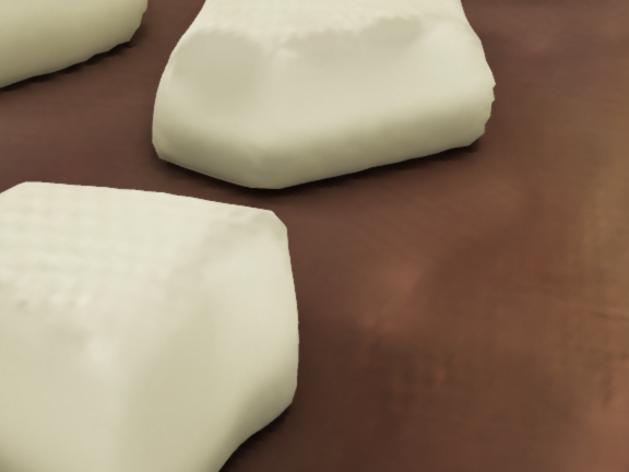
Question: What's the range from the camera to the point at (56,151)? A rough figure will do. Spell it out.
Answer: Thirteen inches

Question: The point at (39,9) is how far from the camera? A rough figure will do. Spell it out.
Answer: Thirteen inches

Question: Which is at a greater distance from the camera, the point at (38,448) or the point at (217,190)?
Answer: The point at (217,190)

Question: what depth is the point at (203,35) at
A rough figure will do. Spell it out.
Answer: Twelve inches

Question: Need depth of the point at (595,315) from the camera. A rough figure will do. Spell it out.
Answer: Twelve inches

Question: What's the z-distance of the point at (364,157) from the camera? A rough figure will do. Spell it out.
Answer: Thirteen inches

